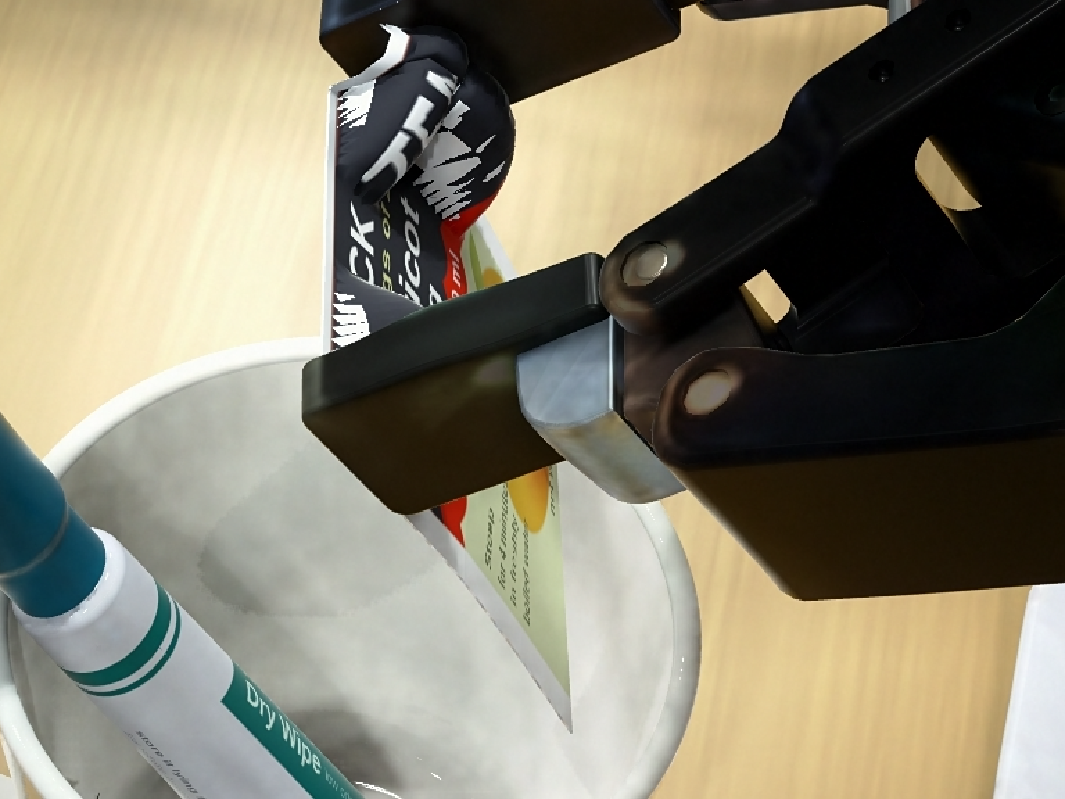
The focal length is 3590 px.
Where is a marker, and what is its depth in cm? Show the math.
Position in the image: (125, 615)
Edges: (137, 749), (231, 659)
Size in pixels = sqrt((231 - 137)**2 + (749 - 659)**2) = 130 px
Actual size ~ 1.8 cm
Depth = focal length * actual size / size in pixels = 3590 * 1.8 / 130 = 49.7 cm
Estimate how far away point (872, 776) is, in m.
0.569
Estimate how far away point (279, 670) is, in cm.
54.5
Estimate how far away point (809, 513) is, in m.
0.345
